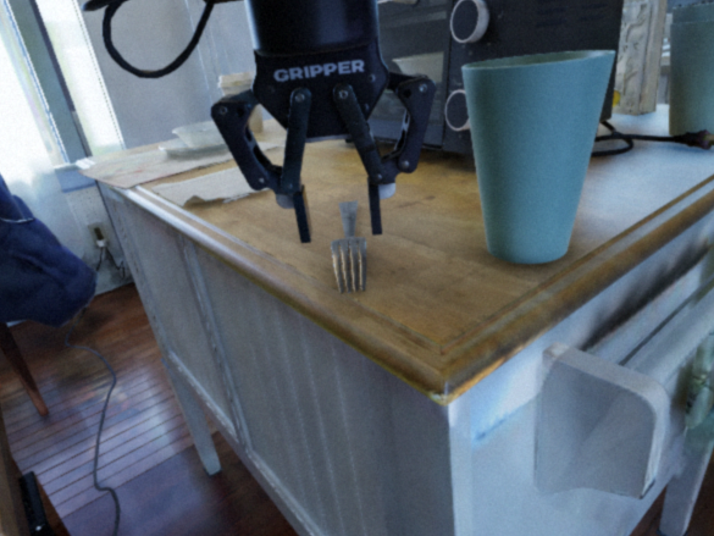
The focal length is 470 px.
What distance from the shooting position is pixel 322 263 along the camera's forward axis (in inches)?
14.53

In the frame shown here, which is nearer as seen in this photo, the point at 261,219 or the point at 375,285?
the point at 375,285

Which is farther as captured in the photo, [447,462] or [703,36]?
[703,36]

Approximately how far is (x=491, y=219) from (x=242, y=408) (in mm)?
577

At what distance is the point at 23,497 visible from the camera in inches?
19.58

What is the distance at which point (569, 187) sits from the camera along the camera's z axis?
29.7 cm

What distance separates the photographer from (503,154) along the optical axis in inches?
11.50

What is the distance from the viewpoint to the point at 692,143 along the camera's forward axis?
1.720 feet

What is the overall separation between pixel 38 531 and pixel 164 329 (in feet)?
2.04

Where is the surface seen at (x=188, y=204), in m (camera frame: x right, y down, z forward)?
(-0.202, -0.076, 0.570)

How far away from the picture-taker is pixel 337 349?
402 mm

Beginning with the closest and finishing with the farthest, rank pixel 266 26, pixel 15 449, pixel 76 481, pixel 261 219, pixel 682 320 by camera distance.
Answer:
pixel 266 26 → pixel 682 320 → pixel 261 219 → pixel 76 481 → pixel 15 449

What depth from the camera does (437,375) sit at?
0.24m

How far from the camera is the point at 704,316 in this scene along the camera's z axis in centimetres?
39.9

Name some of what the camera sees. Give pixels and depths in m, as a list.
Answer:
- white napkin (199,192): 0.604 m
- silver fork (348,211): 0.468 m
- power cord (695,138): 0.517 m
- teal cup (532,145): 0.281 m
- white patterned holder (641,60): 0.693 m

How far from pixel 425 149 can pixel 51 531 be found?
2.133 ft

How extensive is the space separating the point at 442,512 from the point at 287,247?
0.24m

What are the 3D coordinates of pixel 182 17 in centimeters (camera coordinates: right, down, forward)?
(-63.5, -91.0, 174.1)
